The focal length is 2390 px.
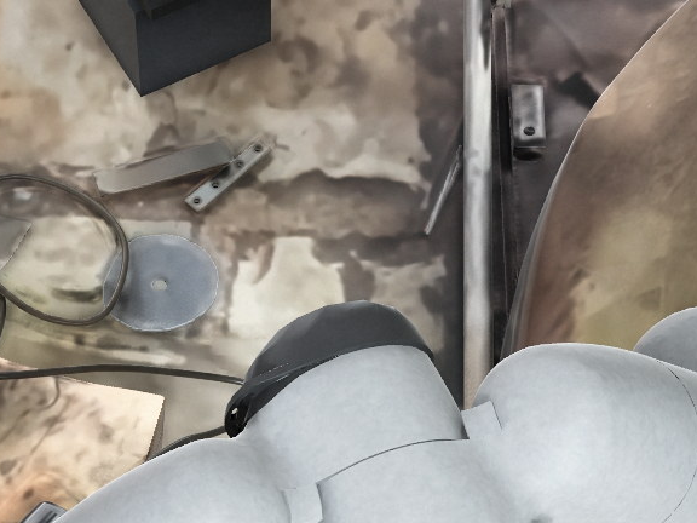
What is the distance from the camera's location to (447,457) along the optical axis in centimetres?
127.2

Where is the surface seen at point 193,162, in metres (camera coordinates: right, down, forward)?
(-0.144, -0.091, 2.216)

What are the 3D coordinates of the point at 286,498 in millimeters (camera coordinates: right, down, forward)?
(-33, 125, 1261)

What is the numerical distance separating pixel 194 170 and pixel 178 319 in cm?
16.4

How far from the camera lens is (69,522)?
1.282 meters

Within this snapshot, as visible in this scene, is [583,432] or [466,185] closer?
[583,432]

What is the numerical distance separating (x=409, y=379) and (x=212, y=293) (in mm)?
857

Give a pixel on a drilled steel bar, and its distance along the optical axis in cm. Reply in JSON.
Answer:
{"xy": [234, 173], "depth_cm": 220.6}

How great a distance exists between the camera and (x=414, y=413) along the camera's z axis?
1280mm

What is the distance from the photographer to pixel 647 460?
130.5 centimetres

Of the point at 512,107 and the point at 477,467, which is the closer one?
the point at 477,467

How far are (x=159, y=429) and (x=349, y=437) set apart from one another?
0.682m

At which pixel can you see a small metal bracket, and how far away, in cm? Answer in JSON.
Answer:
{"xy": [530, 116], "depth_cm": 223.6}

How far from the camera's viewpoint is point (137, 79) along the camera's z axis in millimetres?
2244

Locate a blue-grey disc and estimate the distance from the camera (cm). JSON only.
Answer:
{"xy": [185, 299], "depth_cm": 213.2}

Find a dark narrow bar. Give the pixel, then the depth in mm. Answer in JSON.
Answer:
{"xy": [510, 224], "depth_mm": 2179}

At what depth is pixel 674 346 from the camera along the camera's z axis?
60.27 inches

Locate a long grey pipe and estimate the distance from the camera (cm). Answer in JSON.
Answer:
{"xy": [478, 179], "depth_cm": 218.9}

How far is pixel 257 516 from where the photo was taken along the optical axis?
4.063ft

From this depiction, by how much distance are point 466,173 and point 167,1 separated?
31.5 centimetres

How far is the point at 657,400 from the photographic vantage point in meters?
1.318
